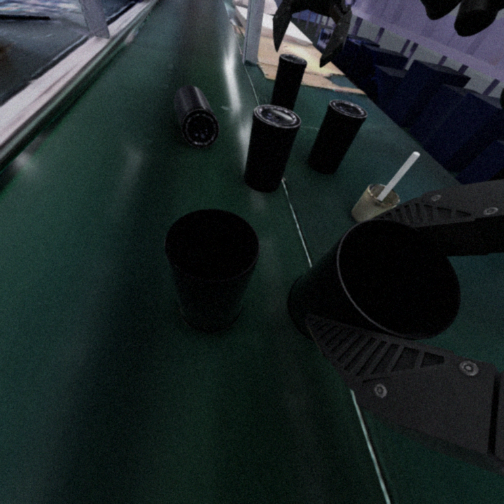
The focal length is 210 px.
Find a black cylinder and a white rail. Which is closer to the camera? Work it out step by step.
Black cylinder: at (203, 239), depth ≈ 17.9 cm
White rail: at (81, 65), depth ≈ 48.7 cm
Compare the depths: 17.9 < 48.7
Answer: black cylinder
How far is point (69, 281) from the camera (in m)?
0.21
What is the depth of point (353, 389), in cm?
8.5
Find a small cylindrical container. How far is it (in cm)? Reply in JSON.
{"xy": [373, 197], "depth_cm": 29.4}
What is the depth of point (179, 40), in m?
0.77
